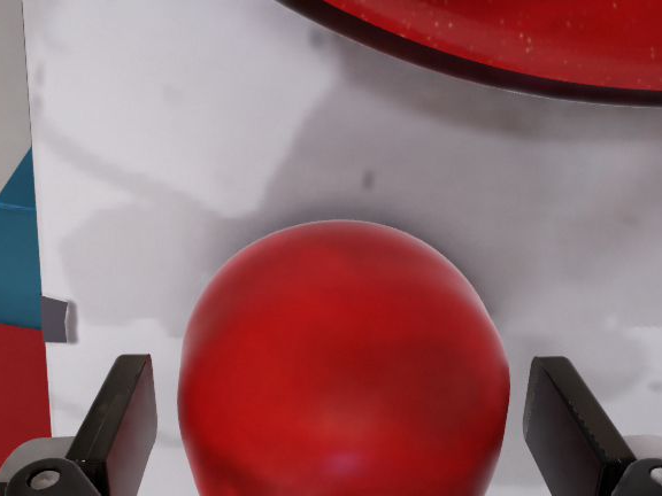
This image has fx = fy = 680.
Say which is nearer to the lens: the spot at (266, 418) or the spot at (161, 200). The spot at (266, 418) sits closer.
Distance of the spot at (645, 71) from the lens? 3.9 inches, roughly.
The spot at (126, 318) — depth? I'd estimate 7.0 inches.
If I'm looking through this camera, how far away is the spot at (110, 353)? Roughly 7.3 inches from the viewpoint.
What's the range from the camera to the spot at (243, 216)? 6.3 inches.
